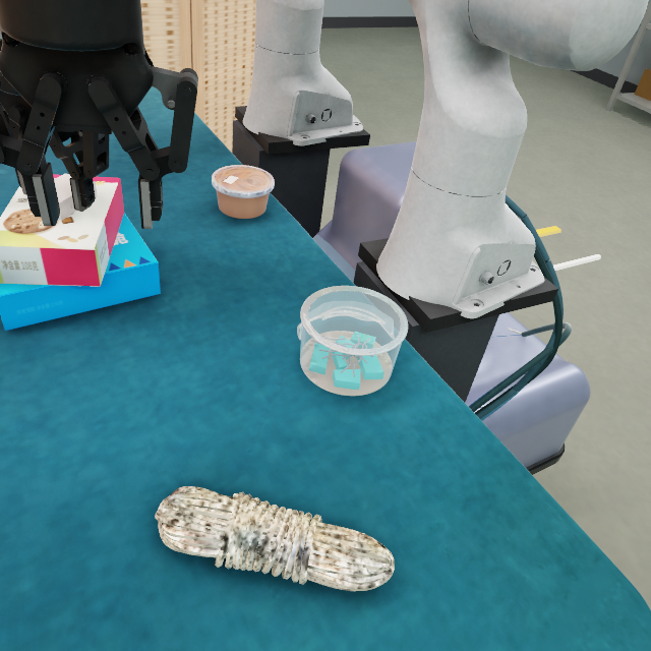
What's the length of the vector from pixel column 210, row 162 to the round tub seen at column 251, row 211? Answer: 192 mm
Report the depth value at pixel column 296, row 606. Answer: 429 mm
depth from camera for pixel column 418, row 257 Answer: 691 mm
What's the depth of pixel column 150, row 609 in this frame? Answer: 416 mm
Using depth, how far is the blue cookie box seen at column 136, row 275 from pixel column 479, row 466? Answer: 413 mm
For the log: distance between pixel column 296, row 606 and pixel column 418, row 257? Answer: 407 mm
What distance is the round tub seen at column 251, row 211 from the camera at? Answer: 835 mm
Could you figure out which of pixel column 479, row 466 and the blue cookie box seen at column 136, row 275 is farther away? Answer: the blue cookie box seen at column 136, row 275
